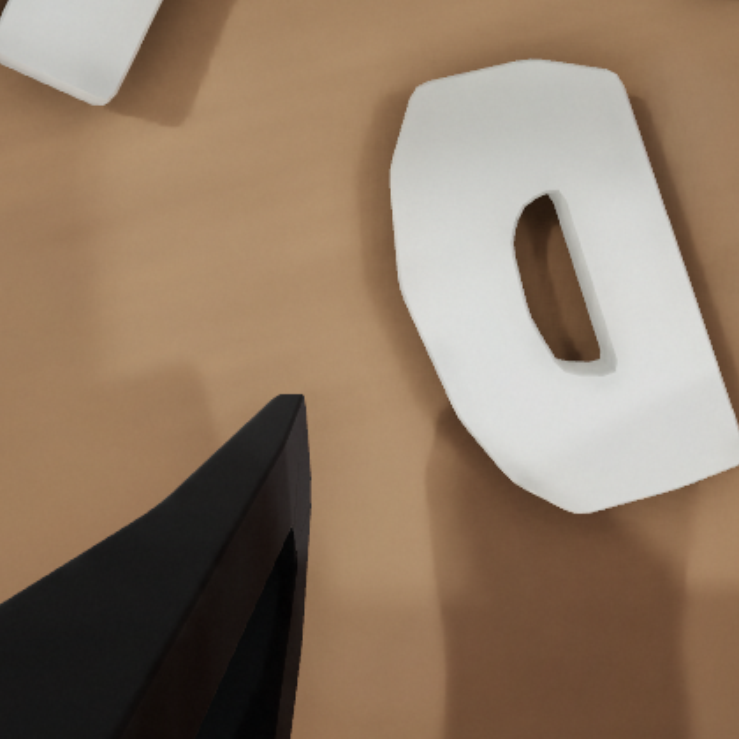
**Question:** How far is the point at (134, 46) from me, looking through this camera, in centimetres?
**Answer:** approximately 15.4 cm

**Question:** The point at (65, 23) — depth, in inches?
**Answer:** approximately 6.0 in

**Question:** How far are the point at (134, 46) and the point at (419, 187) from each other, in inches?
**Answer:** approximately 1.5 in

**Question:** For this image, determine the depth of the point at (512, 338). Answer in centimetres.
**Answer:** approximately 15.8 cm

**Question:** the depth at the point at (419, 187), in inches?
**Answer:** approximately 6.1 in

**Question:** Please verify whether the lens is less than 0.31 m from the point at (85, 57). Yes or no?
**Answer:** yes

